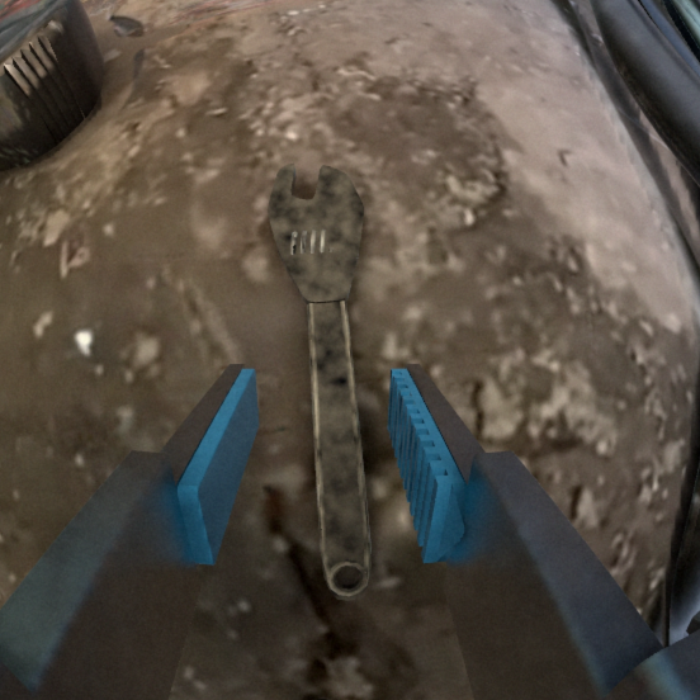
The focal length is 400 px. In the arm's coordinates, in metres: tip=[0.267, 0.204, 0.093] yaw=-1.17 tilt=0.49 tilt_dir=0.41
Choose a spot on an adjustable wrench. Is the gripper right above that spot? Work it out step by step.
Adjustable wrench: pixel (326, 273)
Going straight down, the gripper lands at: (326, 405)
Gap right in the image ≈ 0.000 m
Gap up in the image ≈ 0.046 m
Image right, in the arm's axes = (cos(yaw), sin(yaw)) = (cos(-1.17), sin(-1.17)) = (0.390, -0.921)
Image up, in the arm's axes = (-sin(yaw), cos(yaw)) = (0.921, 0.390)
Move = gap right × image right + gap up × image up = 0.000 × (0.390, -0.921) + 0.046 × (0.921, 0.390) = (0.042, 0.018) m
Goal = tip + move = (0.267, 0.204) + (0.042, 0.018) = (0.309, 0.222) m
Distance to move = √(0.042² + 0.018²) = 0.046 m
Lined up (within 0.02 m)? 0.046 ≥ 0.02, so no
